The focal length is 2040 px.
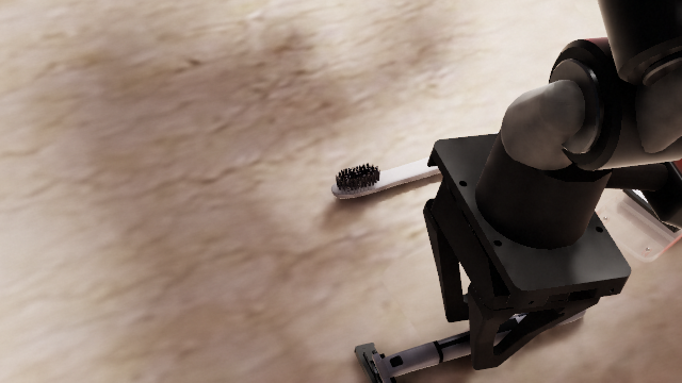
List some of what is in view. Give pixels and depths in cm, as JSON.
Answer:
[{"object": "white toothbrush", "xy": [389, 178], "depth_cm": 113.1}]

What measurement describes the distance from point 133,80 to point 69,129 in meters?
0.051

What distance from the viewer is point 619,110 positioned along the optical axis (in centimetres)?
86.9

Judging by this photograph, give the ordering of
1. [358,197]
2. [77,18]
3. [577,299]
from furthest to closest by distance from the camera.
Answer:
1. [77,18]
2. [358,197]
3. [577,299]

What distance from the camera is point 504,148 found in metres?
0.947

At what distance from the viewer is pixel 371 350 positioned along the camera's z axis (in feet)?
3.484

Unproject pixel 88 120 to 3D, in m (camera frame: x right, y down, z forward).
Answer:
(-0.145, -0.041, 1.174)

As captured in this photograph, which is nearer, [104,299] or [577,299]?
[577,299]

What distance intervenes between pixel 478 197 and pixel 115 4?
34.7 centimetres

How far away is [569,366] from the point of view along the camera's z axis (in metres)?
1.057

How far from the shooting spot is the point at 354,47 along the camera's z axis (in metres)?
1.205

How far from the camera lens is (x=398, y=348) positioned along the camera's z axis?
106.7cm

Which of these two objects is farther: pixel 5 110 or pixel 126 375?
pixel 5 110

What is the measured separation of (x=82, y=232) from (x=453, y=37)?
0.253 meters

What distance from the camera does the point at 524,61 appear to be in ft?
3.918

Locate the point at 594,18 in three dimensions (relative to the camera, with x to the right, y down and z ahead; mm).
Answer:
(151, -103, 1214)

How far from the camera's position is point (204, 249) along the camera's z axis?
3.649 ft

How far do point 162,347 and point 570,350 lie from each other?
0.702 ft
